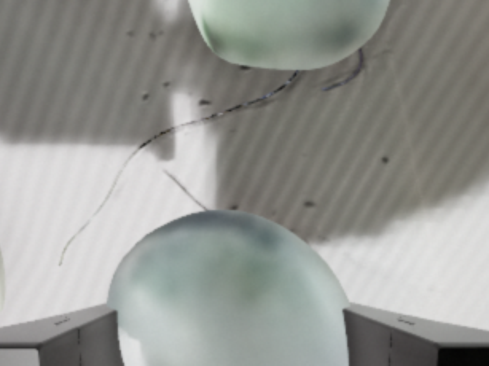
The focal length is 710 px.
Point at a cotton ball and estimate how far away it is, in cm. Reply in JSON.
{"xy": [268, 363], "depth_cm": 15.7}
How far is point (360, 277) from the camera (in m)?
0.27
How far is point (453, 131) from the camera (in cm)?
24.6
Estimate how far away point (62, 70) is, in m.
0.24
